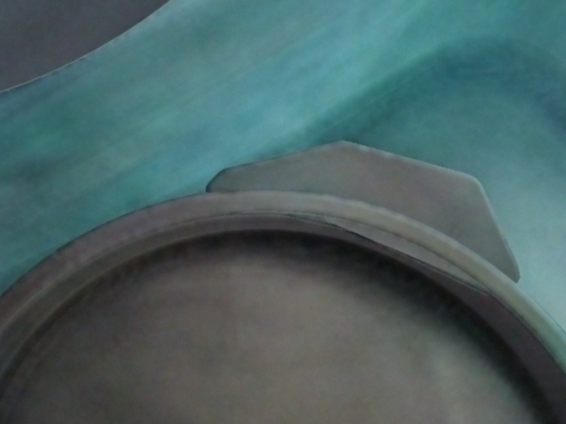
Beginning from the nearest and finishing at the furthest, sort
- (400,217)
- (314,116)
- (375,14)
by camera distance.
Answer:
(400,217) < (375,14) < (314,116)

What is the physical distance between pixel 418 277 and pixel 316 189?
15 mm

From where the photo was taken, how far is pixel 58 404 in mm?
76

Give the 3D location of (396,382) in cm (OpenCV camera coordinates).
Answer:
(1.1, 1.6, 7.6)

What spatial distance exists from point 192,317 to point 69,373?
0.013 m

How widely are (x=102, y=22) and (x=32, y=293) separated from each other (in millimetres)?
34

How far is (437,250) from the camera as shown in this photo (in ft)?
0.225

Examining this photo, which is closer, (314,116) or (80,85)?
(80,85)

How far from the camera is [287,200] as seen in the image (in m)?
0.069

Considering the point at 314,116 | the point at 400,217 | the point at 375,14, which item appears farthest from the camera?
the point at 314,116

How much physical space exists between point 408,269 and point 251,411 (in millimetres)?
20

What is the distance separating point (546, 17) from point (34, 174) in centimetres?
7.7

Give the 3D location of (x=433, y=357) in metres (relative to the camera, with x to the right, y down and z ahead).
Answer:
(0.014, 0.014, 0.077)

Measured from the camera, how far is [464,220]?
2.72 inches

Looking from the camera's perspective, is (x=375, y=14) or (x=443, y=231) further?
(x=375, y=14)

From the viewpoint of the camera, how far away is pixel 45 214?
3.97 inches

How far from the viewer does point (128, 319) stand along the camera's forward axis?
7.6 cm

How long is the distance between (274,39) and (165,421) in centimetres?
4.5

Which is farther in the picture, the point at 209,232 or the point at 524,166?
the point at 524,166

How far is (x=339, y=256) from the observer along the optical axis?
7.7 cm

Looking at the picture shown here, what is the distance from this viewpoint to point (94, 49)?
1.72 inches

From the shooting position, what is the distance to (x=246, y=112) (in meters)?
0.106

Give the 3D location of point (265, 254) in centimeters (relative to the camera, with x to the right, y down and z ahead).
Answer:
(-0.2, 0.4, 7.7)
